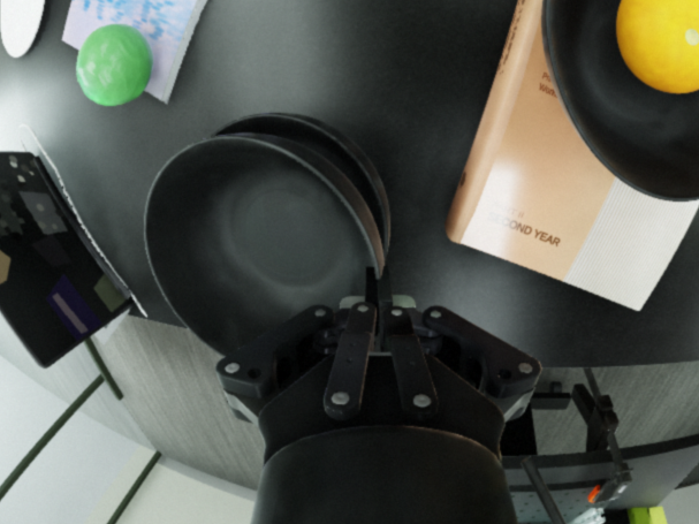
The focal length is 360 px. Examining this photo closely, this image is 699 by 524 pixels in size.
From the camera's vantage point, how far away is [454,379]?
122mm

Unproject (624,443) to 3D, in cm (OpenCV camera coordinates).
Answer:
(138.2, 96.1, 130.8)

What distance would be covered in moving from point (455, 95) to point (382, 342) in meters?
0.19

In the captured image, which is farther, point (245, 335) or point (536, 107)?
point (245, 335)

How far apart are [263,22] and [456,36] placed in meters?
0.16

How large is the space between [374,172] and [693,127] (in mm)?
232

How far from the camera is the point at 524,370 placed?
0.394ft

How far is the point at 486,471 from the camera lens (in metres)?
0.07

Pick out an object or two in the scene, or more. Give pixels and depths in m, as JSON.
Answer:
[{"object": "yellow rounded fruit", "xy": [691, 29], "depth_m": 0.095}, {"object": "white plate", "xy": [23, 31], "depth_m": 0.306}]

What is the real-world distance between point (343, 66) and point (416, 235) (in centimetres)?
15.4

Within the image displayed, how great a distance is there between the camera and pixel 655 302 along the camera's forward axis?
10.60 inches

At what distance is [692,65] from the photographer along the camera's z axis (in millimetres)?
108

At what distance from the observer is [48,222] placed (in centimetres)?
37.5

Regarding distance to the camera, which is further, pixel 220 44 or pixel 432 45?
pixel 220 44

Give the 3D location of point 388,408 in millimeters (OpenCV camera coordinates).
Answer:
(12, 49, 113)

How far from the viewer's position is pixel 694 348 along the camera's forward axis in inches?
10.85

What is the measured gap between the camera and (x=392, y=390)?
0.392 ft

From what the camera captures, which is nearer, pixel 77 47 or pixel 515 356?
pixel 515 356
